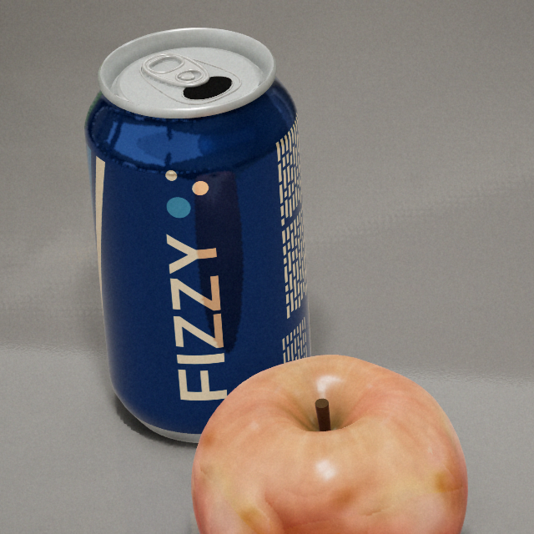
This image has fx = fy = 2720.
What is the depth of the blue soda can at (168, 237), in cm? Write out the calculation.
Real size ≈ 6.5 cm
Endpoints: (96, 245), (304, 223)
Size in pixels = sqrt((304 - 96)^2 + (245 - 223)^2) = 209 px
Depth = focal length * real size / size in pixels = 2720 * 6.5 / 209 = 84.6 cm
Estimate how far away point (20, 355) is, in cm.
92.0
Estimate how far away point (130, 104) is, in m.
0.81
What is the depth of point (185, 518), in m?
0.84
